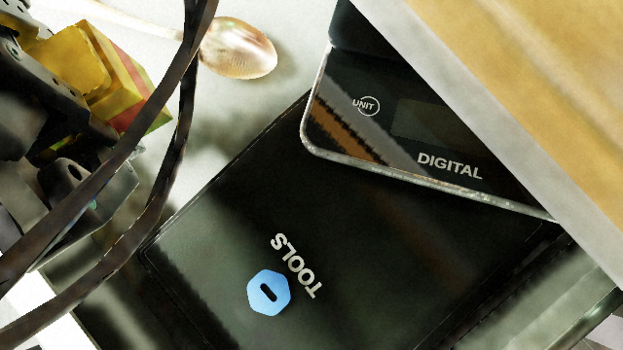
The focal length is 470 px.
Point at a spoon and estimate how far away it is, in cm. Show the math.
Position in the image: (229, 44)
Endpoints: (227, 76), (252, 26)
Size in pixels = √((252 − 227)² + (76 − 26)²) = 56 px
Actual size ≈ 3.1 cm
Depth = focal length × actual size ÷ size in pixels = 470 × 3.1 ÷ 56 = 26.0 cm
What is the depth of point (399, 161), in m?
0.22
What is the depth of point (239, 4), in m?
0.28
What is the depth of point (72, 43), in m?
0.18
